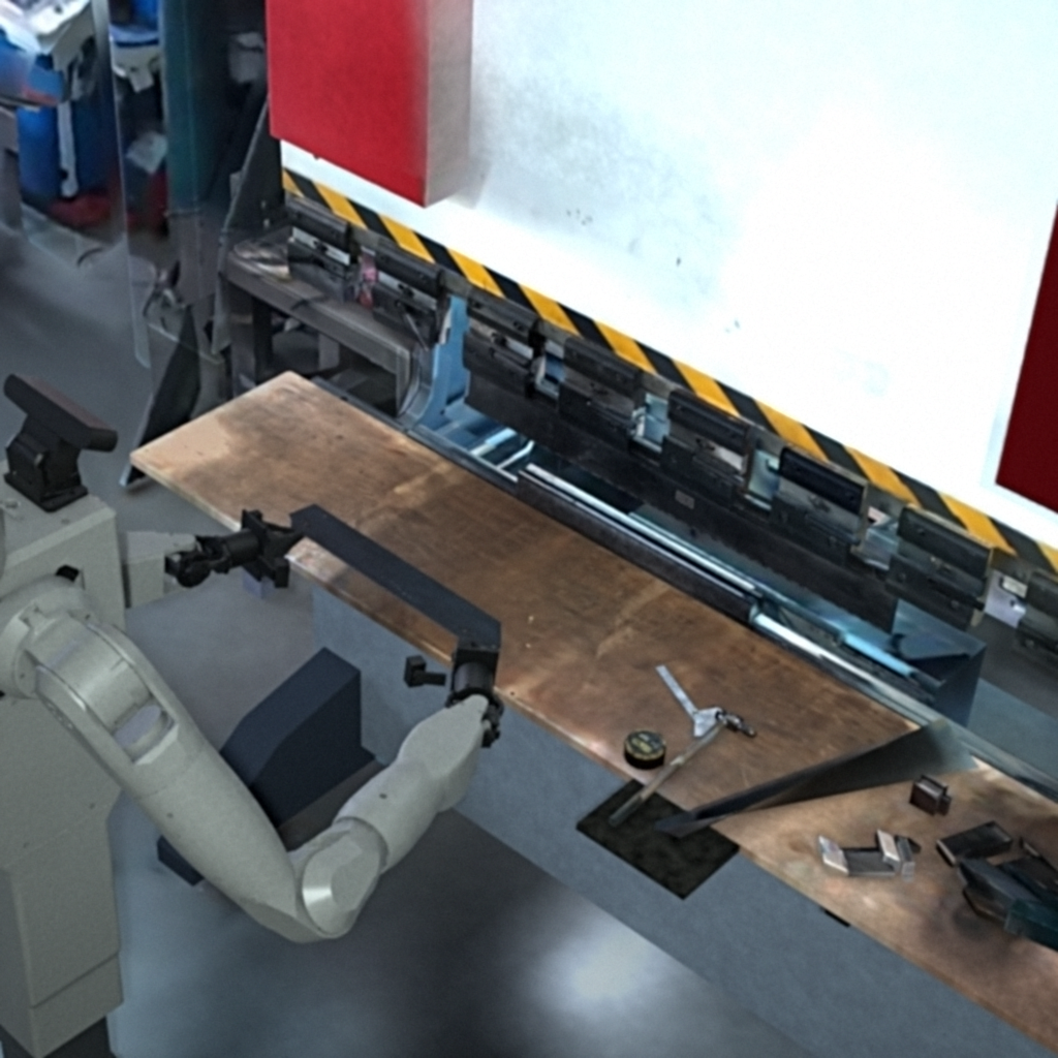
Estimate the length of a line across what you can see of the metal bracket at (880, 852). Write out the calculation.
Physical size ≈ 15.0 cm
Edges: (820, 854), (920, 852)
Apparent size = √((920 - 820)² + (854 - 852)²) = 100 px
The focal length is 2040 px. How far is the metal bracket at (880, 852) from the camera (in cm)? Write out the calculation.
Depth = focal length · physical size / apparent size = 2040 · 15.0 / 100 = 306.0 cm
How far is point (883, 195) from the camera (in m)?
2.82
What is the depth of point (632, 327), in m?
3.26
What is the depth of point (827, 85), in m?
2.80
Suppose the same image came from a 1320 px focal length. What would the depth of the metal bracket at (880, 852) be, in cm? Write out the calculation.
Depth = focal length · physical size / apparent size = 1320 · 15.0 / 100 = 198.0 cm
